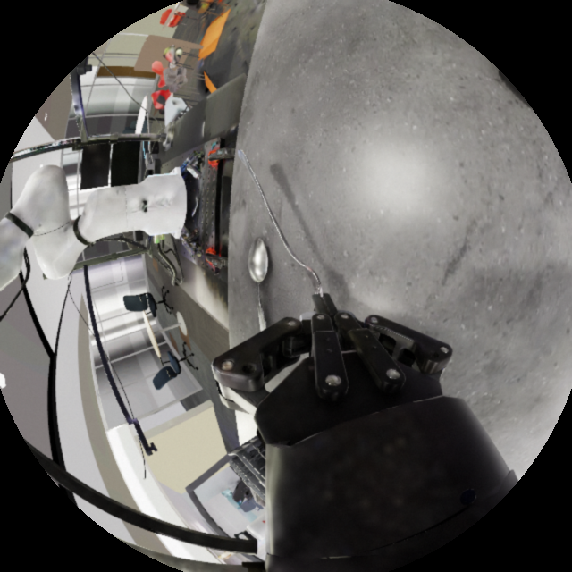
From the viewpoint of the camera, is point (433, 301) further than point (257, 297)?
No

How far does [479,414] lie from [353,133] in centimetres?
27.4

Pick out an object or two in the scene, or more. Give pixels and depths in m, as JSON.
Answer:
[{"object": "silver spoon", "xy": [259, 271], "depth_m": 0.242}]

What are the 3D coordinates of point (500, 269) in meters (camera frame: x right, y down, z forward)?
(0.147, -0.011, 0.089)

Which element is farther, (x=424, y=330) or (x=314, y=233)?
(x=314, y=233)

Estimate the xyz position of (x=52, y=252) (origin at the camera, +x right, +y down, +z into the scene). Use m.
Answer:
(-0.470, -0.067, 0.225)

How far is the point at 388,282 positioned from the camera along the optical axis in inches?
6.09

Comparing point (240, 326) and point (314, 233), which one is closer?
point (314, 233)

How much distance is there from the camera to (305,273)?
0.212 m

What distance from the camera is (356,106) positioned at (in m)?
0.126

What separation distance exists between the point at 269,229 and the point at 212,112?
15.39 inches

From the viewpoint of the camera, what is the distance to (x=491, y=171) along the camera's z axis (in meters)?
0.076

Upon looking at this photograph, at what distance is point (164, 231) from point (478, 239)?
21.81 inches

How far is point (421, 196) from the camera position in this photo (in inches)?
4.69

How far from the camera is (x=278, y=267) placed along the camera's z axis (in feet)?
0.777

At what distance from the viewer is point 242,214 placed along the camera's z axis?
10.18 inches

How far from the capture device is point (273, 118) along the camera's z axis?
0.185 metres

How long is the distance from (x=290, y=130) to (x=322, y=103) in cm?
4.7
